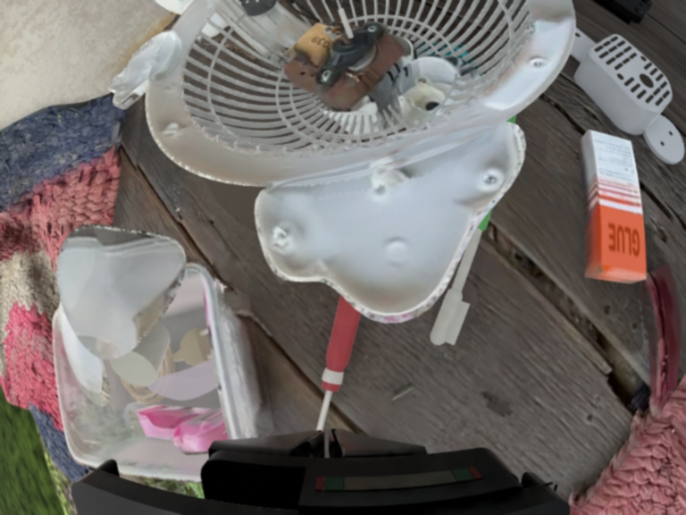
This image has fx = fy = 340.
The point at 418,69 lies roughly 8 inches from the fingertips.
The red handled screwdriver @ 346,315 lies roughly 3 inches from the fingertips.
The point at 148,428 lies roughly 5 inches from the fingertips.
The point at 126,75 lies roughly 10 inches from the fingertips.
